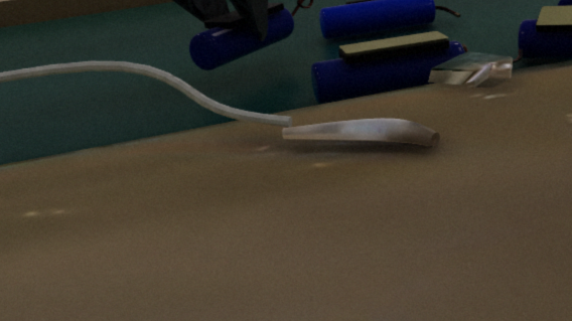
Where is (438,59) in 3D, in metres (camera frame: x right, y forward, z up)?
(0.063, 0.341, 0.042)

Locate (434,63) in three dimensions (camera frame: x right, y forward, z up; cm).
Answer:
(6.1, 34.1, 4.0)

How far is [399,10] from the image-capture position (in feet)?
1.506

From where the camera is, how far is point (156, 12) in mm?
635

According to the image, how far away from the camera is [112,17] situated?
2.092ft

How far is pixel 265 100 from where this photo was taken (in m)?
0.366

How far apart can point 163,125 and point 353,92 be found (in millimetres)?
81

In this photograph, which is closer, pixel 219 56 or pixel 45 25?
pixel 219 56

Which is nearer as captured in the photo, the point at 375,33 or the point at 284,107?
the point at 284,107

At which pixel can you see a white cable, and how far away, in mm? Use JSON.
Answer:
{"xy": [410, 131], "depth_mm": 223}

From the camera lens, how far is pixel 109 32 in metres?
0.576

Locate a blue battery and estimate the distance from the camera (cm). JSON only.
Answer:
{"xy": [388, 8], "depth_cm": 45.9}

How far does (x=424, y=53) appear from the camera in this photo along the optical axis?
0.342m

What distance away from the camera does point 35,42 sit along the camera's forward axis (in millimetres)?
574

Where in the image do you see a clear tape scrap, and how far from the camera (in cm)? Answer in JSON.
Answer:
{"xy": [491, 65], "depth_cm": 27.5}

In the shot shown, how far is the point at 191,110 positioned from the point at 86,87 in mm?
92

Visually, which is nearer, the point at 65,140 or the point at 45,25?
the point at 65,140

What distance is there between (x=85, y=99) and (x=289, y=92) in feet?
0.346

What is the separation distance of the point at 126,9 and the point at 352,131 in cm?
47.6

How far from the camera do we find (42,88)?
1.447ft
